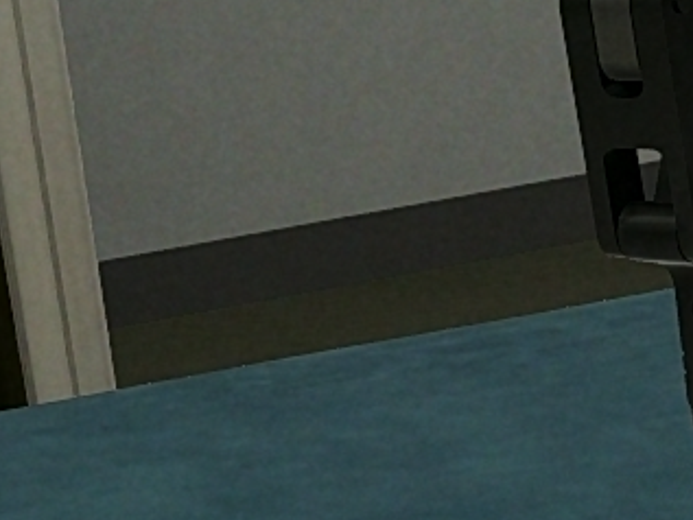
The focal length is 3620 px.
1. Measure how far the spot at pixel (x=381, y=510) and the spot at pixel (x=53, y=510) are from each other. Answer in centimeters. Digits only.
10.5
2. Estimate the real-world distance between the spot at pixel (x=355, y=431) and the spot at pixel (x=228, y=409). Answer in centimeters. Digits only.
5.9
3. Along the viewing direction, how far away is the spot at pixel (x=53, y=510)? Answer in centimeters. Digits only.
107.0
4. What is the Euclidean distance between the spot at pixel (x=497, y=451) and the spot at pixel (x=578, y=16)? Answer in centimeters. Digits only.
37.6
5. Estimate the camera's range to the spot at pixel (x=228, y=409). Answer in centimeters. Digits only.
115.3
6. Quick one: the spot at pixel (x=313, y=501) or the spot at pixel (x=578, y=16), which is farther out from the camera?
spot at pixel (x=313, y=501)
7. How far does the spot at pixel (x=497, y=451) lie from the point of view of this shot? Answer in centimeters. Digits only.
107.0
8. Depth to the spot at pixel (x=355, y=431), please. Answer in centimeters. Digits only.
111.0
